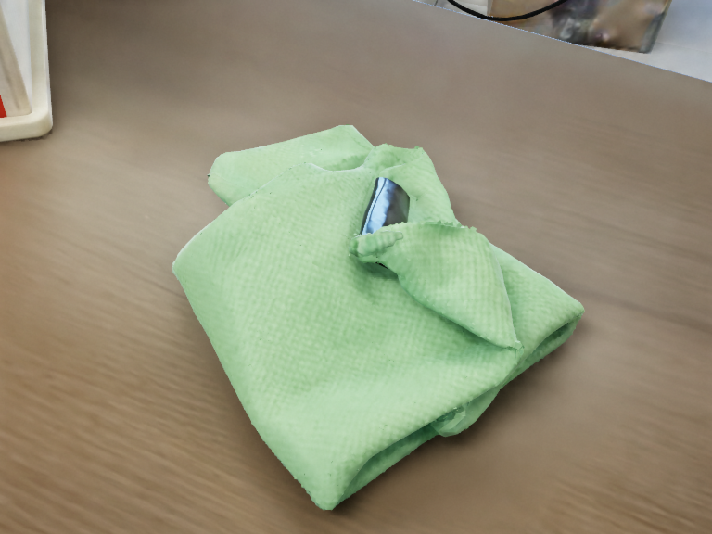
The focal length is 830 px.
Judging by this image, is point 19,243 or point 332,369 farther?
point 19,243

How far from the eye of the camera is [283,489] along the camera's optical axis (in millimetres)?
243

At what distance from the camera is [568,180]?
337mm

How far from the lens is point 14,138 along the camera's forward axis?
0.332 m

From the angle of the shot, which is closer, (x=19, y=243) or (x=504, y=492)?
(x=504, y=492)

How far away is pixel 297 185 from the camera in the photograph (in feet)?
0.852

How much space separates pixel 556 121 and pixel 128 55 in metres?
0.194

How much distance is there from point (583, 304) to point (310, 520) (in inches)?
4.93

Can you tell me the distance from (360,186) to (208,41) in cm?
15.4

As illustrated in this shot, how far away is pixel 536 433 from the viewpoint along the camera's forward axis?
0.851 ft

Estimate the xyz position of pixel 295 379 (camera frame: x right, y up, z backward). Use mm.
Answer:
(-18, -33, -243)

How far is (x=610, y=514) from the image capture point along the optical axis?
0.243m

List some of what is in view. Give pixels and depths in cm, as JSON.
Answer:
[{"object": "green towel", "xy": [383, 262], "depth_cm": 24.3}]

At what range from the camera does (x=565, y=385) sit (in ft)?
0.892

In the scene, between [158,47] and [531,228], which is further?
[158,47]

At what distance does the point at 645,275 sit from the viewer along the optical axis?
1.002 ft

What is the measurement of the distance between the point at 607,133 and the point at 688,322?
0.333 feet

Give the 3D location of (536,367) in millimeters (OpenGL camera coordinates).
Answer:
(60, -33, -276)
